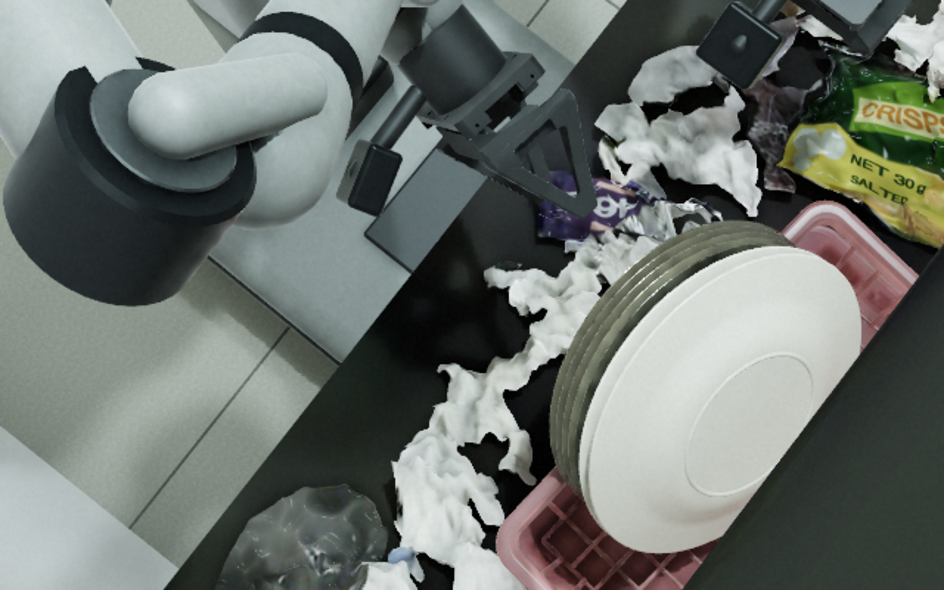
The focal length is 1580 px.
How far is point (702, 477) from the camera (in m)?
1.10
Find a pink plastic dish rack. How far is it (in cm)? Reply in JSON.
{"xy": [522, 574], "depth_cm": 111.2}
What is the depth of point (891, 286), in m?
1.22
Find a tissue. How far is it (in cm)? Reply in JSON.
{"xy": [483, 407], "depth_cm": 123.0}
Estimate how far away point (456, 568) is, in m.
1.20
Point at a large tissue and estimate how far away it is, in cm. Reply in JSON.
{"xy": [422, 500], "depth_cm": 120.4}
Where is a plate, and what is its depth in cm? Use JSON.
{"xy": [615, 286], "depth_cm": 105.4}
